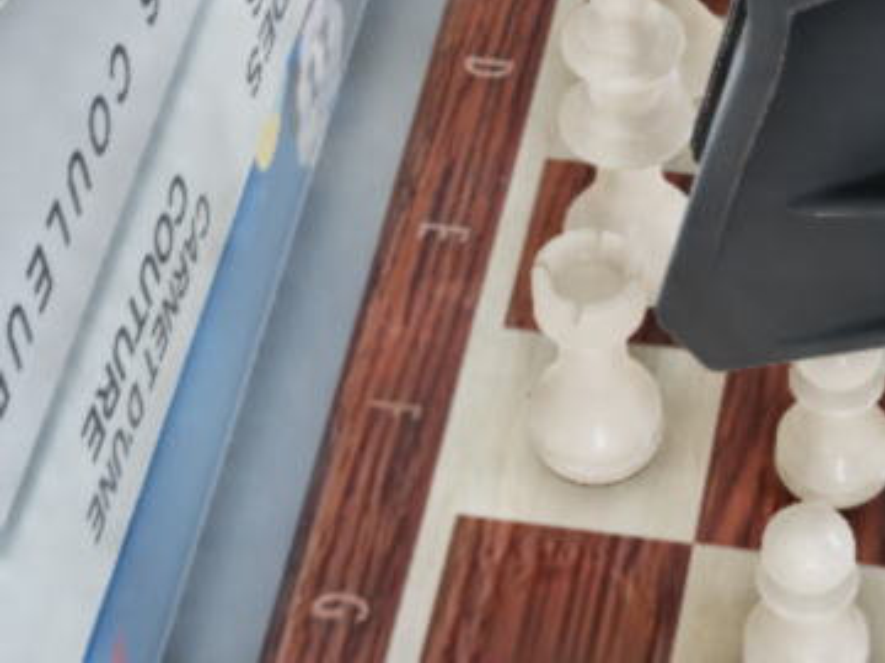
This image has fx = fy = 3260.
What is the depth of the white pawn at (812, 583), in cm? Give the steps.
Actual size ≈ 1.2 cm
Edge pixels: (757, 583), (857, 583)
Size in the image = 857 - 757 = 100 px
Distance from the camera = focal length · actual size / size in the image = 3260 · 1.2 / 100 = 39.1 cm
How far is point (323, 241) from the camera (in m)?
0.481
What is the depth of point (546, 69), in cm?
46.2
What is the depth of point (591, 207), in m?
0.429
